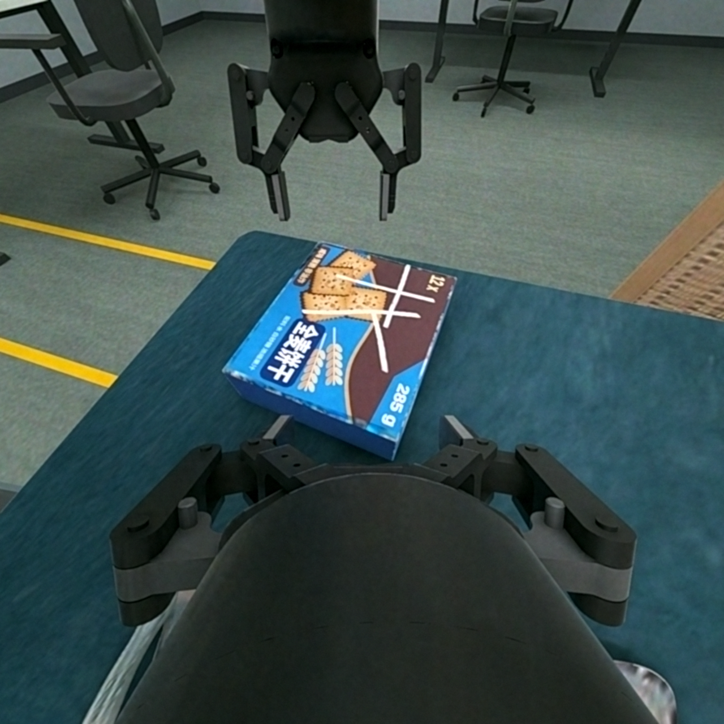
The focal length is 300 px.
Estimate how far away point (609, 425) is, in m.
0.253
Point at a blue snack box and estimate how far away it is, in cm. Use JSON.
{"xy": [366, 337], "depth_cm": 24.4}
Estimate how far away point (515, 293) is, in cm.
33.5
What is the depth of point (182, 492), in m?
0.096
